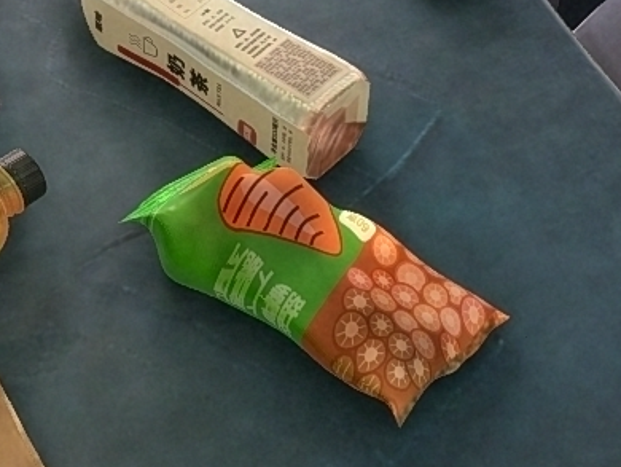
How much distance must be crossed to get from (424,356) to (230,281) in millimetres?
114

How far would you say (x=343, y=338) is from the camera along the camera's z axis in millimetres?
1126

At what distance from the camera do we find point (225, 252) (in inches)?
45.40

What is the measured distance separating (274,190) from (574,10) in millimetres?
666

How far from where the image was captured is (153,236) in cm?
117.7

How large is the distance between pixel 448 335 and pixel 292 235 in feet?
0.328

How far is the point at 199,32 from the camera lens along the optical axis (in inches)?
48.56

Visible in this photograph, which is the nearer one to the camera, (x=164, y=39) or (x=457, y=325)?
(x=457, y=325)

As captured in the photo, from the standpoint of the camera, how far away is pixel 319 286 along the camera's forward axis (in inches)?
44.83

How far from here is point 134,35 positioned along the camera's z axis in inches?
49.54

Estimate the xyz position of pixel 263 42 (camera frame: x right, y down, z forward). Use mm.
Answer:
(-27, -110, 1229)

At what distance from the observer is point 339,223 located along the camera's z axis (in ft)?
3.810

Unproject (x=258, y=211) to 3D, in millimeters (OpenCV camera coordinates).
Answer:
(-28, -12, 1155)

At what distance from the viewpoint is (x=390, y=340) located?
1125mm

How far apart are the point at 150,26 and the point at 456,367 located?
10.96 inches

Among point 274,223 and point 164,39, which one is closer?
point 274,223

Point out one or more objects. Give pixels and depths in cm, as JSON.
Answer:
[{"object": "beige milk tea bottle", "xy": [292, 98], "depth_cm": 120.0}]
